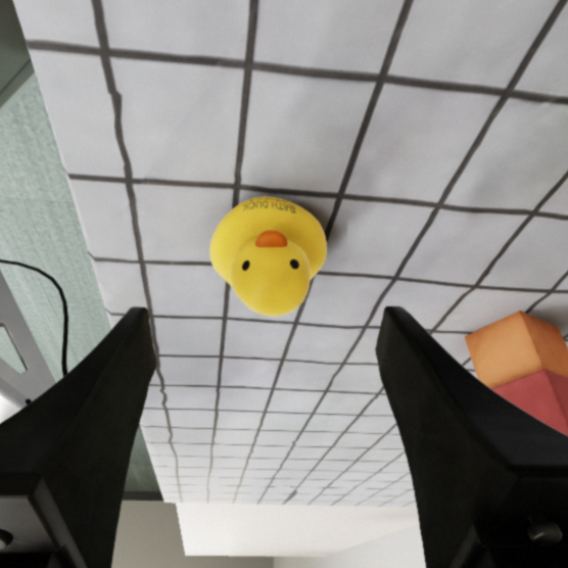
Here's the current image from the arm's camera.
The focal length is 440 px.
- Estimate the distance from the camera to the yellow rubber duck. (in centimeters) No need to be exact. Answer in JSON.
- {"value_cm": 14}
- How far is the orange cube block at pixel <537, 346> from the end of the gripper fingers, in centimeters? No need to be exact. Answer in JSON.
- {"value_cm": 15}
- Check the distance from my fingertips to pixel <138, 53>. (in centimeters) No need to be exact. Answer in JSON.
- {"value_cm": 9}
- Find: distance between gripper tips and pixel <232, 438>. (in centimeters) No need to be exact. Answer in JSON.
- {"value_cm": 30}
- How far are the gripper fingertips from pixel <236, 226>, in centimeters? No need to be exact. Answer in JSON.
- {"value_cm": 4}
